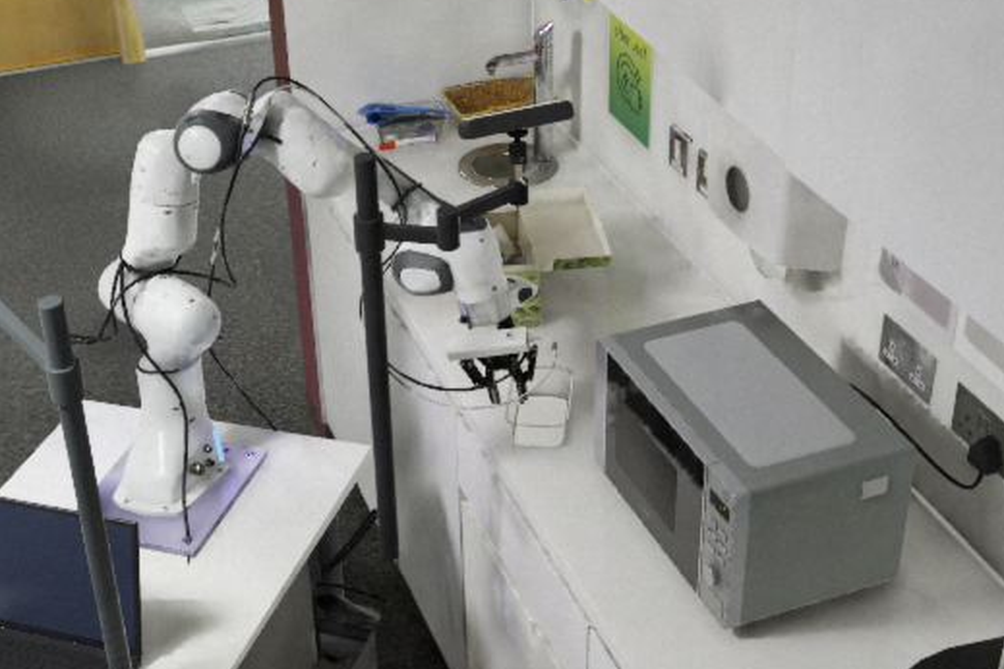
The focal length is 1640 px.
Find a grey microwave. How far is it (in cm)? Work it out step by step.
Pixel: (708, 401)
Opposite edges: (656, 325), (857, 589)
Size in the image = sqrt((857 - 656)^2 + (589 - 325)^2) = 332 px
Real size: about 49.7 cm
Distance = focal length * real size / size in the image = 1640 * 49.7 / 332 = 245.5 cm
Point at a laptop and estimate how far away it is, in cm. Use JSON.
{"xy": [35, 666], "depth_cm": 252.4}
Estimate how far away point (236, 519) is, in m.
2.835
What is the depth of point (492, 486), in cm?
279.0
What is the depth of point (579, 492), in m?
2.621
